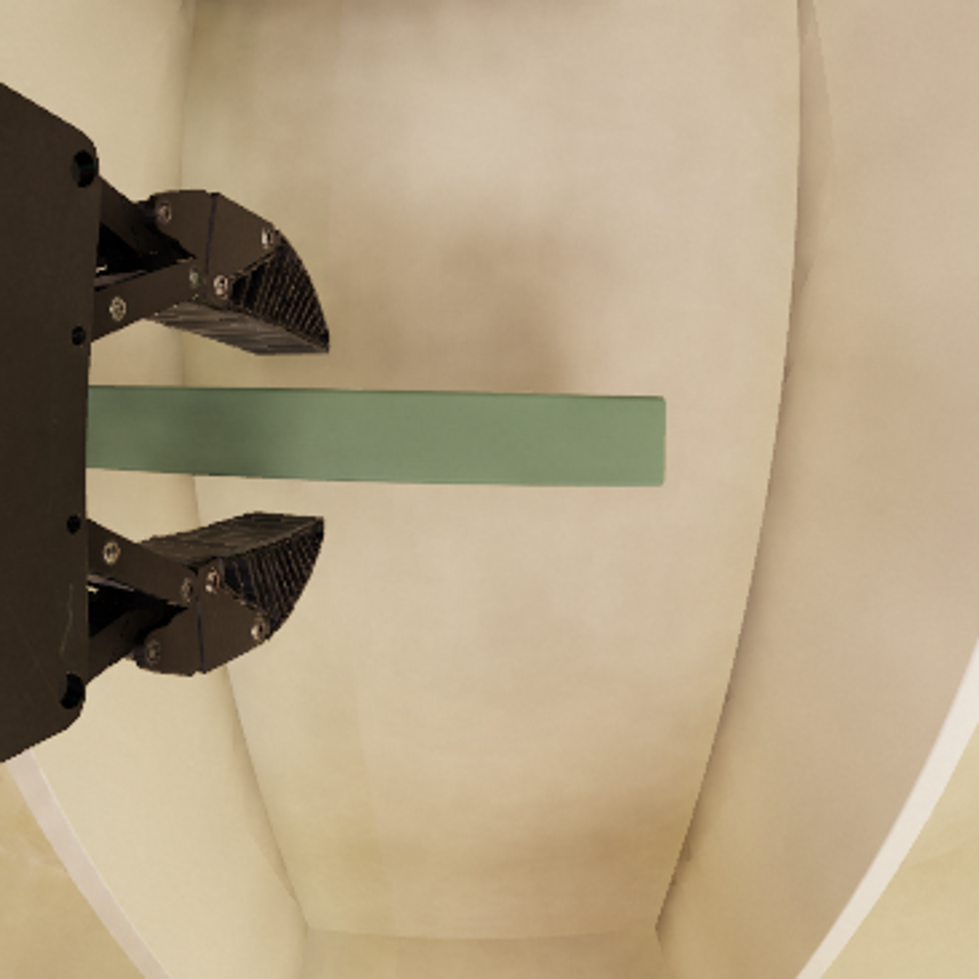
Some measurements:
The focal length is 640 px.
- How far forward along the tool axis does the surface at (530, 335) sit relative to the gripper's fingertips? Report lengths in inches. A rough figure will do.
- about 6 in
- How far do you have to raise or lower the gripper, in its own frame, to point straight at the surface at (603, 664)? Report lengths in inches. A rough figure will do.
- down by 6 in
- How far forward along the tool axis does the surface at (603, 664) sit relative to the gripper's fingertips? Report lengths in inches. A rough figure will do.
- about 9 in
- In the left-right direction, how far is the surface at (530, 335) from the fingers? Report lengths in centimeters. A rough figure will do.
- right by 6 cm
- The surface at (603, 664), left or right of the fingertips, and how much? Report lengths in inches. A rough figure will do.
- right by 4 in
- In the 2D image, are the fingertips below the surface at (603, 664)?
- no
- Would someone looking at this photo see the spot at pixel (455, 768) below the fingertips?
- yes
